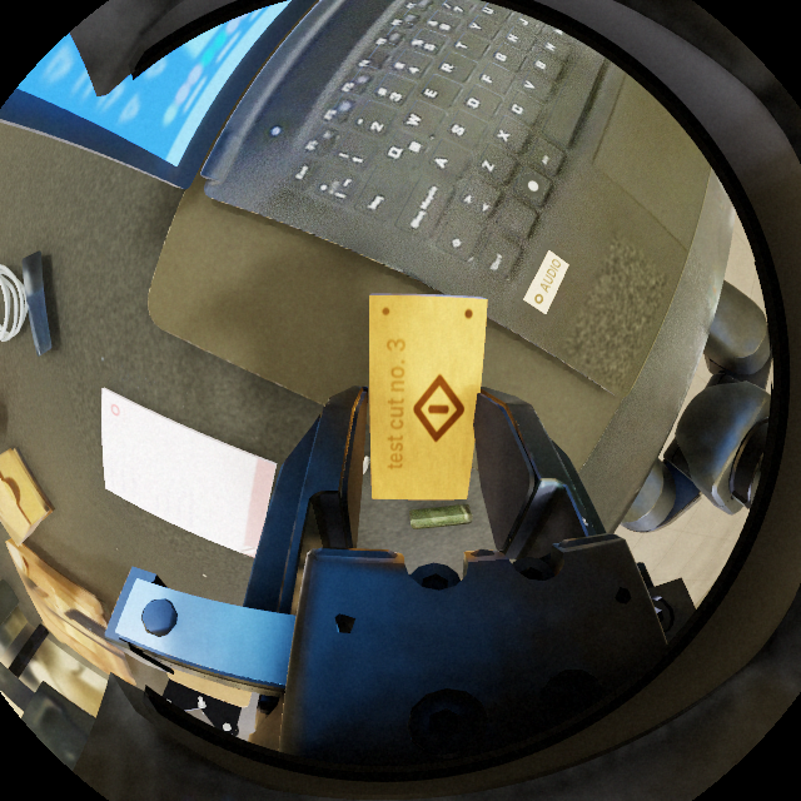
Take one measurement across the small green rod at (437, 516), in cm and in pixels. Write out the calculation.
Physical size ≈ 3.7 cm
Edge pixels: (410, 520), (471, 513)
Apparent size = sqrt((471 - 410)^2 + (520 - 513)^2) = 61 px
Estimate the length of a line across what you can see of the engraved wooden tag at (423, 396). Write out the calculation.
Physical size ≈ 3.2 cm
Edge pixels: (369, 396), (476, 396)
Apparent size = 476 - 369 = 107 px
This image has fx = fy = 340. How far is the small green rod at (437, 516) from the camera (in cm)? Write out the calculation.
Depth = focal length * physical size / apparent size = 340 * 3.7 / 61 = 20.6 cm
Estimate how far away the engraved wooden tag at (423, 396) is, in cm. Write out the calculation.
Depth = focal length * physical size / apparent size = 340 * 3.2 / 107 = 10.2 cm
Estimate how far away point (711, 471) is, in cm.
23.7
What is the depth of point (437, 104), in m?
0.106
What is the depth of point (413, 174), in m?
0.117
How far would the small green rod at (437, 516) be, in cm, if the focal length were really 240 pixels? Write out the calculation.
Depth = focal length * physical size / apparent size = 240 * 3.7 / 61 = 14.6 cm
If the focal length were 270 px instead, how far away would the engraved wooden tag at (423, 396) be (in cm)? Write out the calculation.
Depth = focal length * physical size / apparent size = 270 * 3.2 / 107 = 8.1 cm
